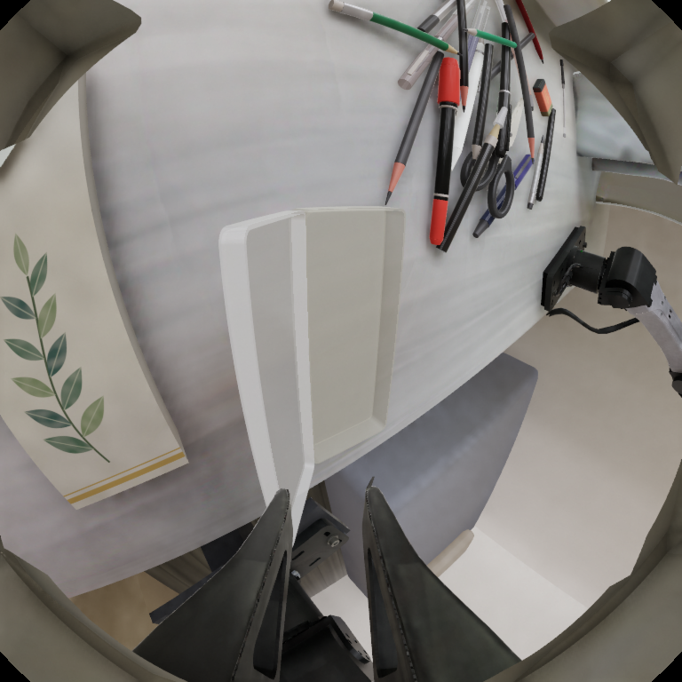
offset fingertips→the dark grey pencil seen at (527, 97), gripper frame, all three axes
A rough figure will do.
Right 0.18 m / up 0.21 m / forward 0.21 m

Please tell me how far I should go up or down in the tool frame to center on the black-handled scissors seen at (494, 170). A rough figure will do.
Up 0.12 m

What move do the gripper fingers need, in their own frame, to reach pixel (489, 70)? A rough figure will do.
Right 0.12 m / up 0.21 m / forward 0.18 m

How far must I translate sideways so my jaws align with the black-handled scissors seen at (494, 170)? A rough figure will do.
Right 0.13 m

